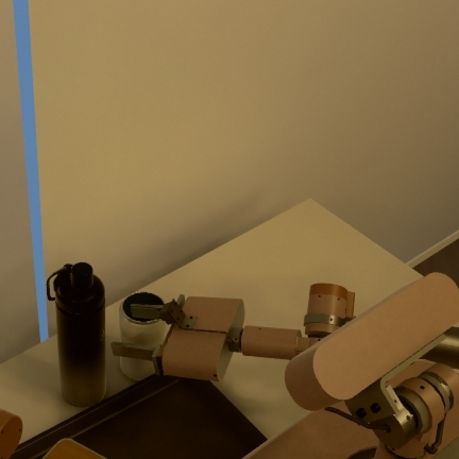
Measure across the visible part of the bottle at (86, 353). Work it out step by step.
True size ≈ 7.2 cm
Endpoints: (58, 354), (106, 353)
Apparent size = √((106 − 58)² + (354 − 353)²) = 48 px
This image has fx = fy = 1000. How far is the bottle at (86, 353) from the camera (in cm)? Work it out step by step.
Distance = focal length × true size / apparent size = 1000 × 7.2 / 48 = 150.0 cm
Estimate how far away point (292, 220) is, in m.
1.978
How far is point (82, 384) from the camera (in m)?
1.542
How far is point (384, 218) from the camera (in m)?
2.543
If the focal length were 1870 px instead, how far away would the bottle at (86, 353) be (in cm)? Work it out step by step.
Distance = focal length × true size / apparent size = 1870 × 7.2 / 48 = 280.5 cm
